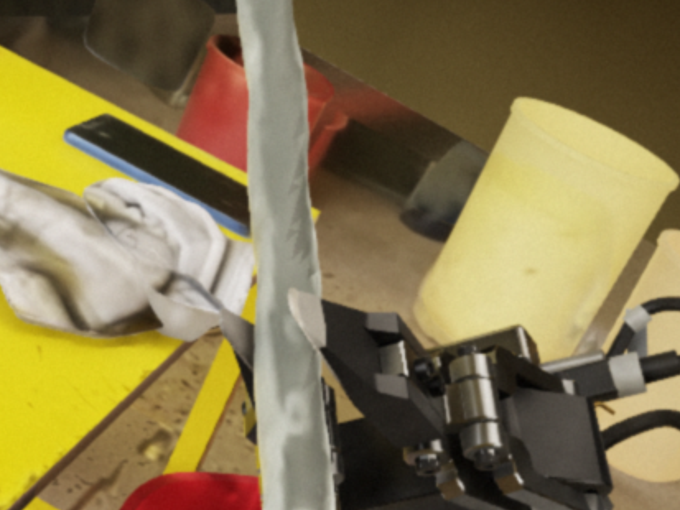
Input: Does the rod located at x=290, y=418 or the rag located at x=25, y=239 sit farther from the camera?
Output: The rag
Input: Say the depth of pixel x=33, y=262. Roughly is fine. Say it as you would aloud.
Output: Sixty-six centimetres
Input: What distance is pixel x=486, y=394 from the camera at? Roughly is fine. Say it as you would aloud.
Output: Twenty-nine centimetres
Input: Between the rod located at x=290, y=418 and the rag located at x=25, y=239, what's the distance? Roughly is fine. Say it as you would aloud.
Output: Forty-seven centimetres
Input: Measure the straight-line distance from pixel x=33, y=262 to pixel x=442, y=456. Roughly is fine. Say it as you would aloud.
Output: Forty-two centimetres
Input: How far back from the lens is pixel x=269, y=244? Roughly is fine. Say it as you would aloud.
Output: Twenty-six centimetres
Input: the depth at pixel x=442, y=456? Roughly is fine. Say it as you would aloud.
Output: Twenty-nine centimetres
